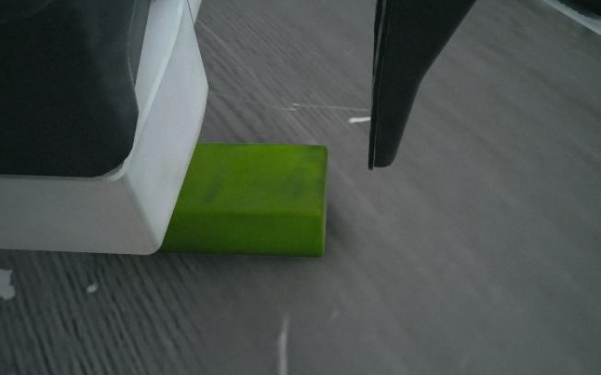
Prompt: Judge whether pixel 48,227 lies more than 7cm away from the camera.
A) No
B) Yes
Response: B)

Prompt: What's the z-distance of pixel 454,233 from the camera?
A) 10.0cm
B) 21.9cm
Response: B)

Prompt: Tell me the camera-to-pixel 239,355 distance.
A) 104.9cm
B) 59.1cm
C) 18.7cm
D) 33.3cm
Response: C)

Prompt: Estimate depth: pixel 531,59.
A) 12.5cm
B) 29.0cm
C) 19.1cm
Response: B)

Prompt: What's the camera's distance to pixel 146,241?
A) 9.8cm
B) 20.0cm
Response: A)

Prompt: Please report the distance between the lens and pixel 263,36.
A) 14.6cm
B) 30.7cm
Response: B)

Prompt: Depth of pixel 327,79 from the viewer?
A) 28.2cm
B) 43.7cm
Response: A)

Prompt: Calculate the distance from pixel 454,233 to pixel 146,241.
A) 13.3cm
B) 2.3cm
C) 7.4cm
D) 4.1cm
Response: A)

